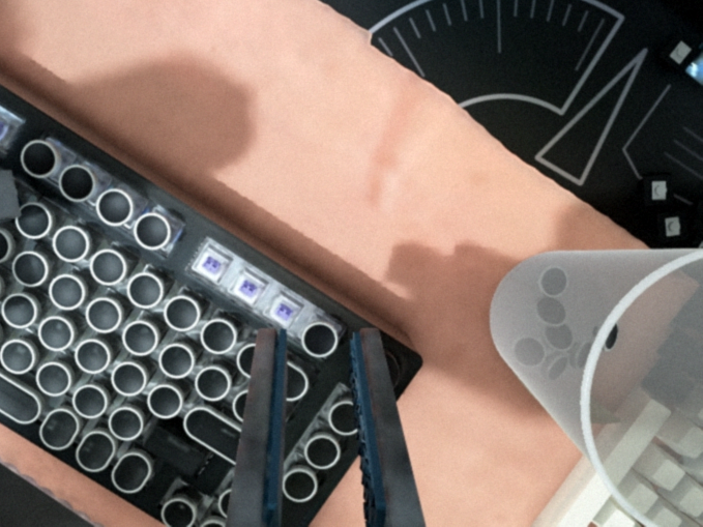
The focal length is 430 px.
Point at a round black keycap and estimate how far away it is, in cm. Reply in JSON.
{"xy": [153, 236], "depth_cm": 18.8}
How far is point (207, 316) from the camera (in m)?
0.202
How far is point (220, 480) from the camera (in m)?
0.207
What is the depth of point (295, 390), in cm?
19.4
